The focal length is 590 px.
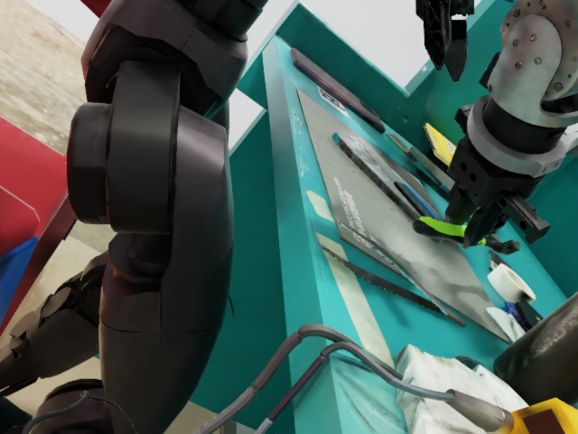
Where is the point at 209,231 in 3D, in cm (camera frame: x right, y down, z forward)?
(-5.6, 1.1, 42.0)

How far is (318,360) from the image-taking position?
0.287 m

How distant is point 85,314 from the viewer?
0.771 m

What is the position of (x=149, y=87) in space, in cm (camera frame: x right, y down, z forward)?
(-9.9, -9.2, 42.0)

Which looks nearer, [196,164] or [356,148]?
[196,164]

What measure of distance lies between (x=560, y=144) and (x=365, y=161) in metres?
0.265

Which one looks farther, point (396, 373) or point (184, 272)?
point (184, 272)

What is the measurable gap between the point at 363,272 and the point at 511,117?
0.454 feet

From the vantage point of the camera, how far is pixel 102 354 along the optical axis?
1.604 ft

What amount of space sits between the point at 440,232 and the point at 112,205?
0.753 feet

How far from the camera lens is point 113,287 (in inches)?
18.09

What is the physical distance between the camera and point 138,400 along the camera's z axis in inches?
20.18

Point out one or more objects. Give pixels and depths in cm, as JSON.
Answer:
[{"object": "pale green cleaning cloth", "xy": [514, 334], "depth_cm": 51.7}]

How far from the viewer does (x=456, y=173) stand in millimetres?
391

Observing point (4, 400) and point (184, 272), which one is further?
point (4, 400)

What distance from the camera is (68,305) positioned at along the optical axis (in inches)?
30.53

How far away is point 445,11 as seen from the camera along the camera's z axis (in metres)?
0.651

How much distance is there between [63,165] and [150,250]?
1.328 ft
